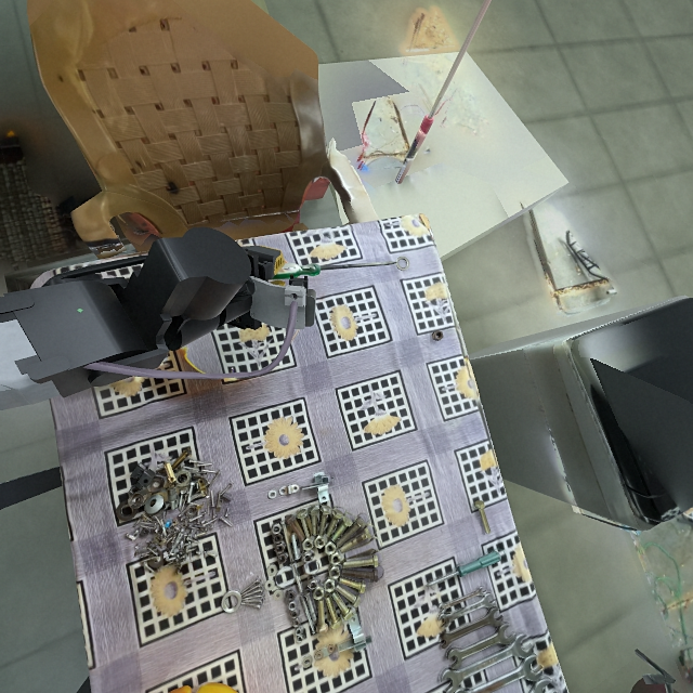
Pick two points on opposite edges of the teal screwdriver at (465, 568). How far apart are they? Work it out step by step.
Real size ≈ 14.7 cm
Endpoints: (426, 586), (500, 554)
Apparent size = √((500 - 426)² + (586 - 554)²) = 81 px
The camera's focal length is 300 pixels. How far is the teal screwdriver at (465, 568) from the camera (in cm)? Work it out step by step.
Distance = focal length × real size / apparent size = 300 × 14.7 / 81 = 54.4 cm
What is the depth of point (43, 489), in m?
0.600
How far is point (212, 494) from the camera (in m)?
0.488
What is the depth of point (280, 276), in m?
0.431
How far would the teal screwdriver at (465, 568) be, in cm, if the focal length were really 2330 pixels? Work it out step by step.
Distance = focal length × real size / apparent size = 2330 × 14.7 / 81 = 422.9 cm
